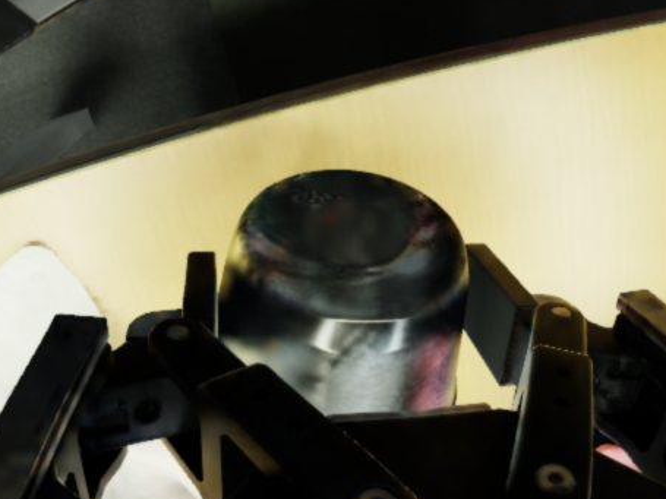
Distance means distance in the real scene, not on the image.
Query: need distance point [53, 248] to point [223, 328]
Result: 5.3 inches.
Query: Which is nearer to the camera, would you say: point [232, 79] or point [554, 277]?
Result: Point [554, 277].
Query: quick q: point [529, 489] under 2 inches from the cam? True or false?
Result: False.
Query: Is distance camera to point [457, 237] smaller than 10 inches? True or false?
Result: True.
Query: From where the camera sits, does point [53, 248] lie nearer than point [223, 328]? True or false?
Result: False.
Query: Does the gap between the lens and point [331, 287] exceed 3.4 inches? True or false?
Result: True.
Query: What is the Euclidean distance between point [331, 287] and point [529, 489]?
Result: 2.7 inches.
